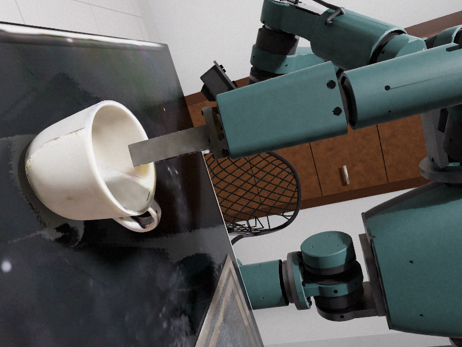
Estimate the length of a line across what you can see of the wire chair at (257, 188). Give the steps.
Actual span ≈ 36.5 cm
Edges: (222, 200), (298, 175)
Apparent span = √((298 - 222)² + (200 - 175)²) = 80 px
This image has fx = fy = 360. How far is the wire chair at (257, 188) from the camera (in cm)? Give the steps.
Depth = focal length · actual span / apparent span = 360 · 36.5 / 80 = 164.2 cm
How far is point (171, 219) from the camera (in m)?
0.46
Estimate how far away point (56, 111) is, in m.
0.30
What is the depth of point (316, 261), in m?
0.72
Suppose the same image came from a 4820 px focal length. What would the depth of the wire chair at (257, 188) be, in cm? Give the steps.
Depth = focal length · actual span / apparent span = 4820 · 36.5 / 80 = 2199.1 cm
